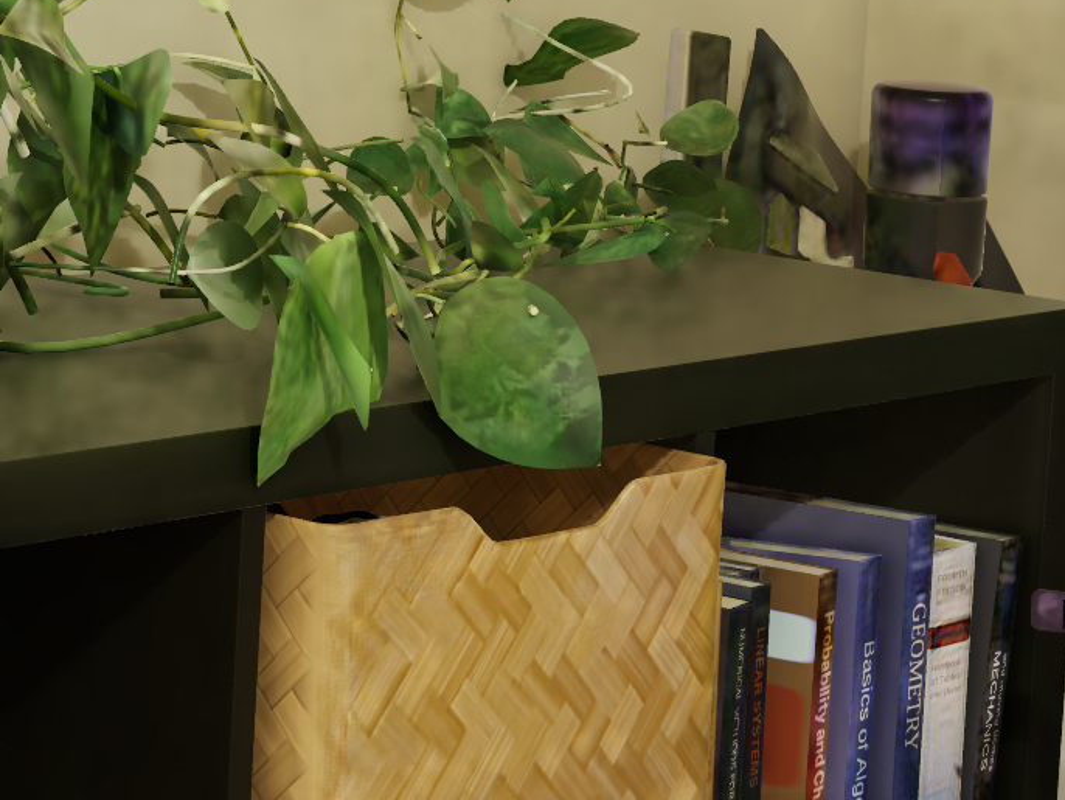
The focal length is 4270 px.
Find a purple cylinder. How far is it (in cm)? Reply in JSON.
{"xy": [904, 149], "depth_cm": 280.8}
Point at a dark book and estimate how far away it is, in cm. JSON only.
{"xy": [738, 645], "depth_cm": 231.7}
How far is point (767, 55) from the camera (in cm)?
286.7
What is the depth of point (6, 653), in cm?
204.6
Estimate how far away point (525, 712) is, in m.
2.079
